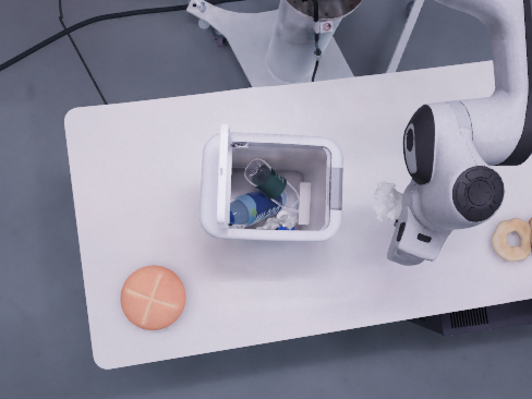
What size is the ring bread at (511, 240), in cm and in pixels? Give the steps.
Physical size ≈ 10.2 cm
Edge pixels: (511, 219), (511, 261)
Size in the image = 261 - 219 = 42 px
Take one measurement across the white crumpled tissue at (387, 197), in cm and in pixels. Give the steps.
Physical size ≈ 6.8 cm
Edge pixels: (382, 221), (391, 183)
Size in the image = √((391 - 382)² + (221 - 183)²) = 39 px
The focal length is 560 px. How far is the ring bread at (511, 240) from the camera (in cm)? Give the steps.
Distance = focal length · physical size / size in the image = 560 · 10.2 / 42 = 136.0 cm
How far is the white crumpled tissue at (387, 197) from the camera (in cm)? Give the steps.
Distance = focal length · physical size / size in the image = 560 · 6.8 / 39 = 97.6 cm
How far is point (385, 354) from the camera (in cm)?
210.2
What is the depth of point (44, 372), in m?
2.006
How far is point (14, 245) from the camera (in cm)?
201.4
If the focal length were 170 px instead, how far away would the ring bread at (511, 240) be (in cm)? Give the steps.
Distance = focal length · physical size / size in the image = 170 · 10.2 / 42 = 41.3 cm
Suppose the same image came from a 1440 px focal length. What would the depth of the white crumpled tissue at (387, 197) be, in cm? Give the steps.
Distance = focal length · physical size / size in the image = 1440 · 6.8 / 39 = 251.1 cm
